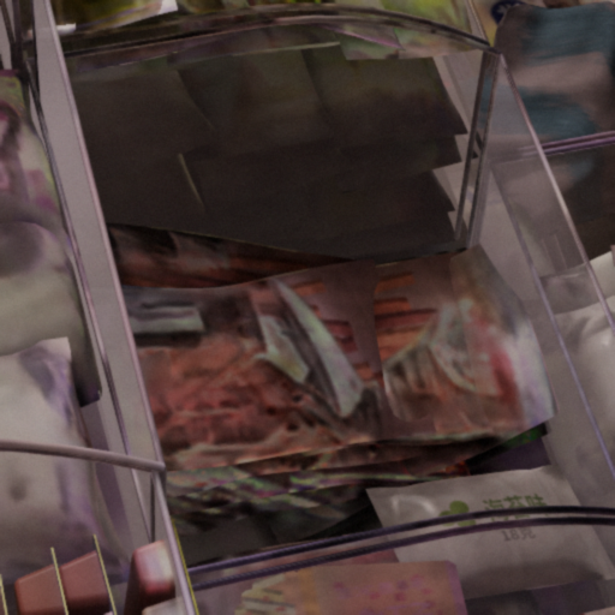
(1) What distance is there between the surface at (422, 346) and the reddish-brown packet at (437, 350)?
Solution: Approx. 1 cm.
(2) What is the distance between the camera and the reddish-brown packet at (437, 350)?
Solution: Approx. 124 cm.
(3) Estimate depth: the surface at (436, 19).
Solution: Approx. 124 cm.
